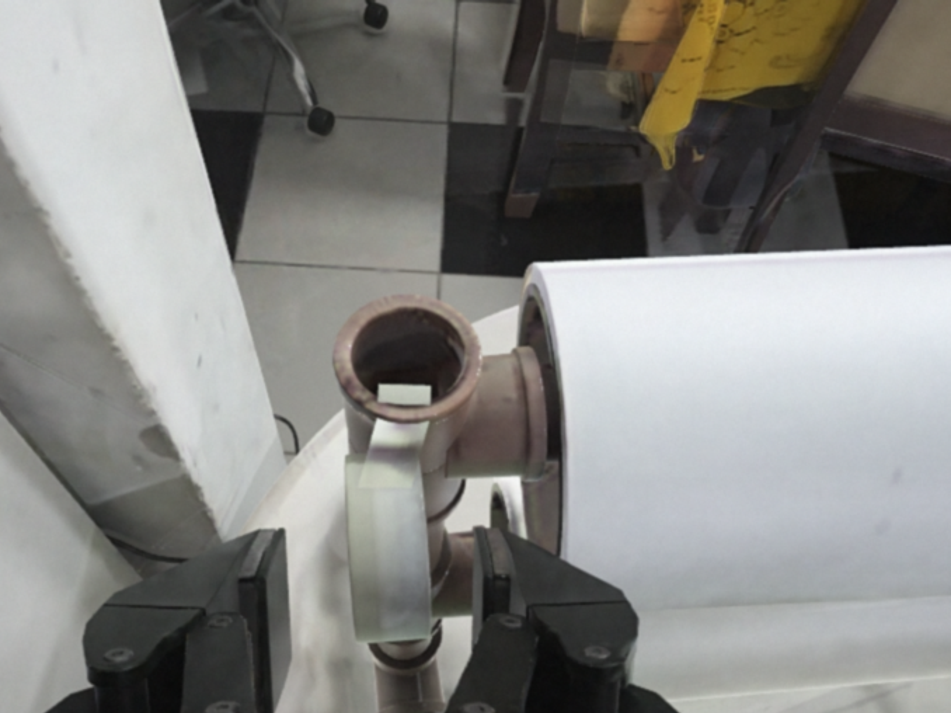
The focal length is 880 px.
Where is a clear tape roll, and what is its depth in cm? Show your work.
Location: (385, 580)
Edge pixels: (386, 421), (388, 641)
Span in the image = √((388 - 386)² + (641 - 421)²) = 220 px
Actual span ≈ 4.6 cm
Distance = focal length · actual span / span in the image = 880 · 4.6 / 220 = 18.4 cm
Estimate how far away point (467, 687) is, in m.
0.104
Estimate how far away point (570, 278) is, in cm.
22.7
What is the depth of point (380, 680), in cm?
39.7
